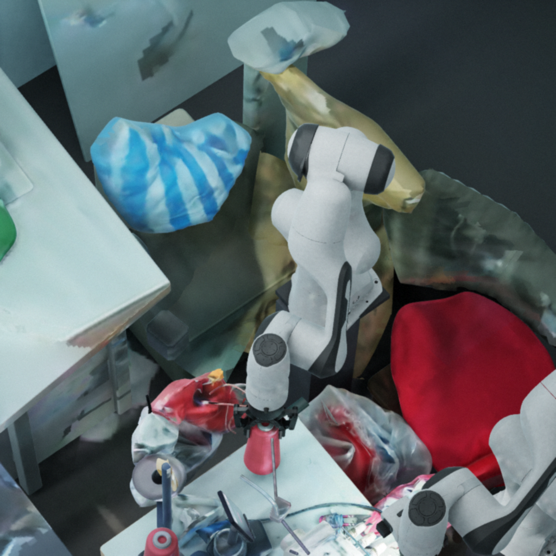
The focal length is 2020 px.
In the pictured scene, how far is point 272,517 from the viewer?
4059 millimetres

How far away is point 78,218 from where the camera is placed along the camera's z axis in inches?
188.51

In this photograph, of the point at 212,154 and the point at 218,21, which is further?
the point at 218,21

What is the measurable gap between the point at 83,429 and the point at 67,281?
69.3 centimetres

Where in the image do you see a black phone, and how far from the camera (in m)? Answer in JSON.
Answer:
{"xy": [235, 515], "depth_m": 4.193}

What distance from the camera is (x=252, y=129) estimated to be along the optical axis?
5.339m

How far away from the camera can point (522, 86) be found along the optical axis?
19.220ft

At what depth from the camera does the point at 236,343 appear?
5.181 m

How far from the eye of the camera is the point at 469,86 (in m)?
5.853

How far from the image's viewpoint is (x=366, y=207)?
200.46 inches

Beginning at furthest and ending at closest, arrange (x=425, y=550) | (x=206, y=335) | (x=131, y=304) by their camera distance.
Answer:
(x=206, y=335) > (x=131, y=304) > (x=425, y=550)

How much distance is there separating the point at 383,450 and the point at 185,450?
0.564 metres

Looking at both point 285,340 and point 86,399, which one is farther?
point 86,399

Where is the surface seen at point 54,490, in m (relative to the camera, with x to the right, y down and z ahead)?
(-0.578, 0.547, 5.220)

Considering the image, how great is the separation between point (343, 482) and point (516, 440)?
20.32 inches

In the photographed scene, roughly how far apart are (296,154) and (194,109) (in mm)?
1797

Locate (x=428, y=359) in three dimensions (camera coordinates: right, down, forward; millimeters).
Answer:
(364, 196, 4893)

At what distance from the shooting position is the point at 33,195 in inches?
189.57
